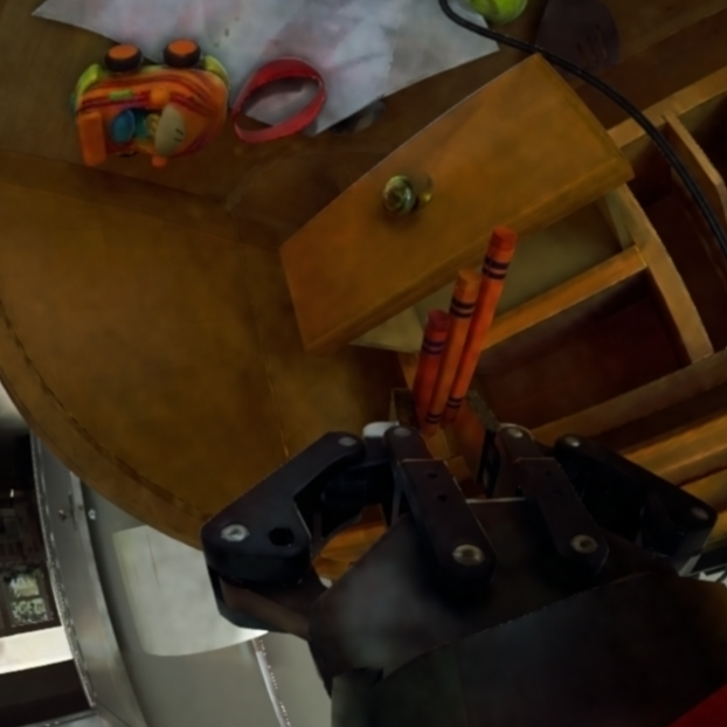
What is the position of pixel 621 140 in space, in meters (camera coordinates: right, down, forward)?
(0.191, -0.164, 0.253)

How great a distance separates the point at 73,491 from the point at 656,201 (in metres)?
1.962

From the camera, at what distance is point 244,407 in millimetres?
347

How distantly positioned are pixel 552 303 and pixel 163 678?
1681 millimetres

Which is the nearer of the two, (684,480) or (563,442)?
(563,442)

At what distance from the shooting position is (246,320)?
388 mm

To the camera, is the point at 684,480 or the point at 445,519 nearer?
the point at 445,519

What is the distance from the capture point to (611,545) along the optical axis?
8.2cm

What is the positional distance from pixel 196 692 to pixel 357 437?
141.2 cm

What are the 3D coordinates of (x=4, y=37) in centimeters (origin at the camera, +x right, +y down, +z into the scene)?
(-24.0, -23.2, 16.4)

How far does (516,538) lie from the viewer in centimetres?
8.6

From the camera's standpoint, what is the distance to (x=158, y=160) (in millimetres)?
281

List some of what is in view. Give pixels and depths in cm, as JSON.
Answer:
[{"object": "orange toy car", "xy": [174, 101], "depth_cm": 23.9}, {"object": "red crayon", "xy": [429, 373], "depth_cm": 15.3}, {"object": "tennis ball", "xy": [500, 0], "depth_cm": 21.7}, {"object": "red ring", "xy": [297, 119], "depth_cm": 32.6}, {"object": "orange crayon", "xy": [459, 299], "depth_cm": 13.2}]

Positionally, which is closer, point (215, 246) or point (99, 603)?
point (215, 246)

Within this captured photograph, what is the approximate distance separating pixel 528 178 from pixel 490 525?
0.156 metres

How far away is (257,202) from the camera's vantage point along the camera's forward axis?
423 millimetres

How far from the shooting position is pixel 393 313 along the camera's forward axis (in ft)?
0.791

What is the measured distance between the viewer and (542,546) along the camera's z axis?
8.3 centimetres
